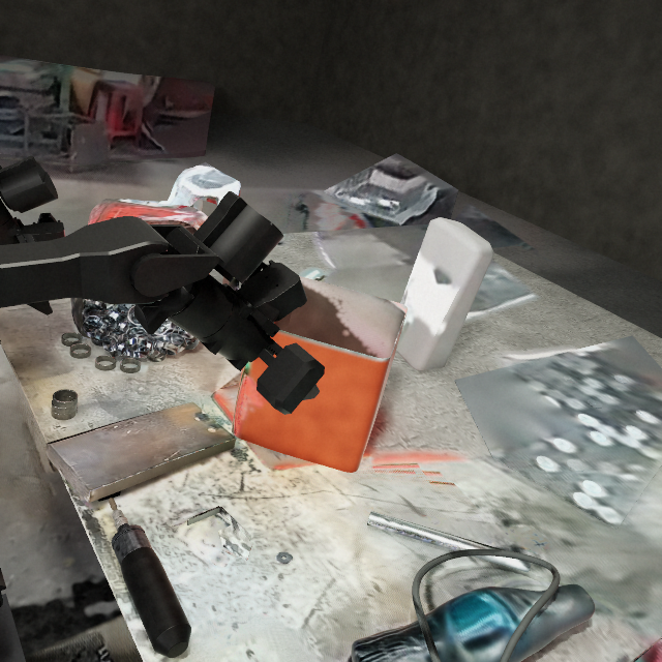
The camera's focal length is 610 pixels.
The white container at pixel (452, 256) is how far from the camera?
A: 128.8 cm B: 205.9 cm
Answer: A: 128.8 cm
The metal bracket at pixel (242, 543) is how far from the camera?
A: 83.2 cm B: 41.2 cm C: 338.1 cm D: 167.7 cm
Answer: A: 83.2 cm
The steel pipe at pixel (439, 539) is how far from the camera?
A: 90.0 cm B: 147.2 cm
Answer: A: 90.0 cm
